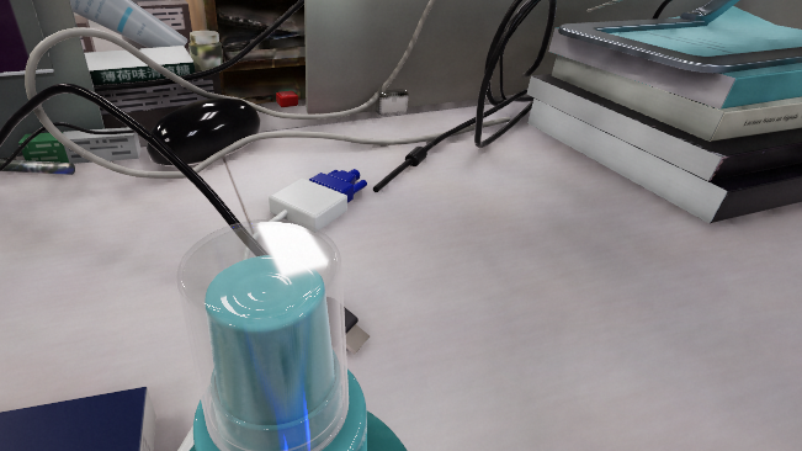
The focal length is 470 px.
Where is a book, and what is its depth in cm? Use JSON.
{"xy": [679, 186], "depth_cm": 37.0}
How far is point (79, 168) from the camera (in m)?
0.41
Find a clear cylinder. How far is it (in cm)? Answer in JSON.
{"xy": [258, 330], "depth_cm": 4.8}
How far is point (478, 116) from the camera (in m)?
0.41
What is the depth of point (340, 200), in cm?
34.4
